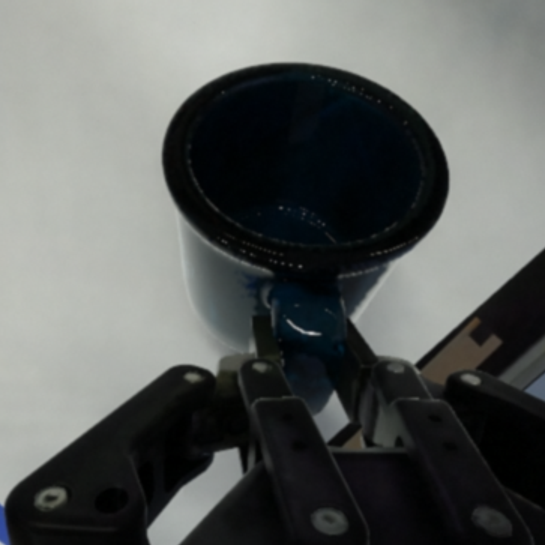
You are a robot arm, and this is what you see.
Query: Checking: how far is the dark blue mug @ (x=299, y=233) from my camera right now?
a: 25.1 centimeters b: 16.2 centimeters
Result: a: 25.1 centimeters
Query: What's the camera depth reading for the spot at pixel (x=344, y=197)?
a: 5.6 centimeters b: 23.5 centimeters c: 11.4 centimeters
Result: b: 23.5 centimeters
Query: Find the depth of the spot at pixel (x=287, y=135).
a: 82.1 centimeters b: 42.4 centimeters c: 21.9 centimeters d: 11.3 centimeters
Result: c: 21.9 centimeters
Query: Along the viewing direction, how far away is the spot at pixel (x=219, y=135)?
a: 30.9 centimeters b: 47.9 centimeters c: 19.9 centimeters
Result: c: 19.9 centimeters
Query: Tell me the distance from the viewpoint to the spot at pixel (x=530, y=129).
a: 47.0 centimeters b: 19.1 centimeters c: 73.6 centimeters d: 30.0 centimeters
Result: d: 30.0 centimeters
